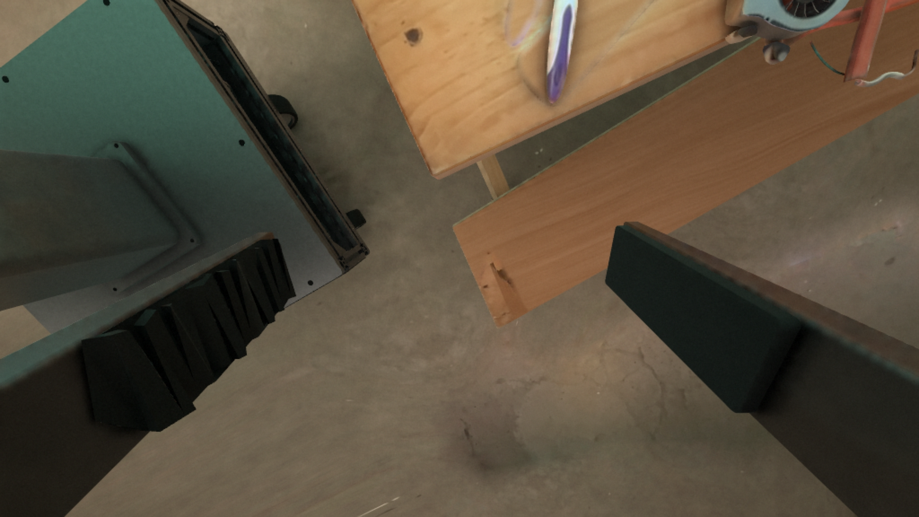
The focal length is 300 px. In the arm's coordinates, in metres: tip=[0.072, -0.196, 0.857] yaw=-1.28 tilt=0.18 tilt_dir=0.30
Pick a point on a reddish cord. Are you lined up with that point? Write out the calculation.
Reddish cord: at (861, 50)
Spot straight below the gripper: (454, 194)
Gap right in the picture ~ 0.233 m
Gap up in the picture ~ 0.089 m
Picture right, in the arm's axes = (cos(yaw), sin(yaw)) = (cos(-1.28), sin(-1.28)) = (0.287, -0.958)
Picture up, in the arm's axes = (-sin(yaw), cos(yaw)) = (0.958, 0.287)
Move = gap right * picture right + gap up * picture up = 0.233 * (0.287, -0.958) + 0.089 * (0.958, 0.287) = (0.152, -0.198) m
Goal = tip + move = (0.072, -0.196) + (0.152, -0.198) = (0.224, -0.394) m
Distance to move = sqrt(0.152**2 + (-0.198)**2) = 0.250 m
Lined up (within 0.02 m)? 0.250 >= 0.02, so no
